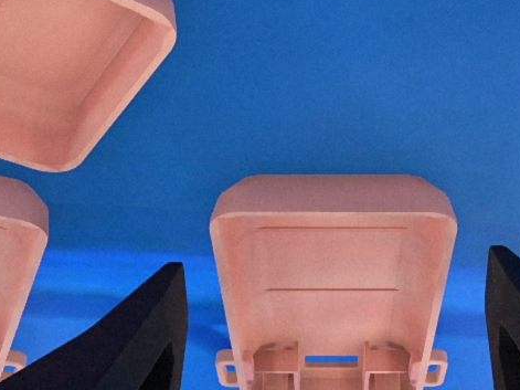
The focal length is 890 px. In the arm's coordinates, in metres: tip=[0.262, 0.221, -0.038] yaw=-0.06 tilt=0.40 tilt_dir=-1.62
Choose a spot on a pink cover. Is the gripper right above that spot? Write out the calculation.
Pink cover: at (340, 275)
Where the gripper would land: (336, 236)
Error right in the picture ≈ 0.001 m
Error up in the picture ≈ -0.016 m
Picture right, in the arm's axes = (cos(yaw), sin(yaw)) = (cos(-0.06), sin(-0.06)) = (0.998, -0.060)
Picture up, in the arm's axes = (-sin(yaw), cos(yaw)) = (0.060, 0.998)
Move = error right * picture right + error up * picture up = 0.001 * (0.998, -0.060) + (-0.016) * (0.060, 0.998) = (0.000, -0.016) m
New position = tip + move = (0.262, 0.221) + (0.000, -0.016) = (0.262, 0.205) m
Distance to move = sqrt(0.000^2 + (-0.016)^2) = 0.016 m
Lined up (within 0.02 m)? 0.016 < 0.02, so yes
